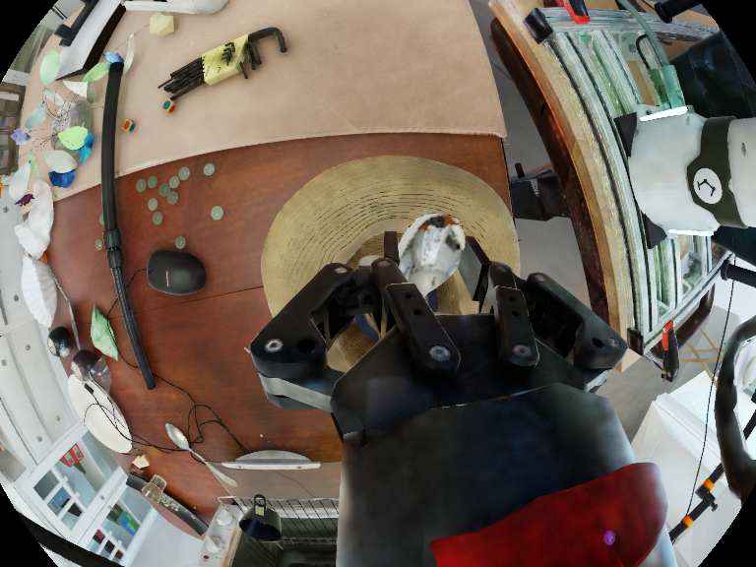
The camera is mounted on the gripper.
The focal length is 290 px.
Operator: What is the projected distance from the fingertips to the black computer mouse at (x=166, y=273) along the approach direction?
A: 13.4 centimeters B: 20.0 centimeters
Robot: A
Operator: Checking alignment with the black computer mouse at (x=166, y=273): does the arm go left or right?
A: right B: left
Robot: B
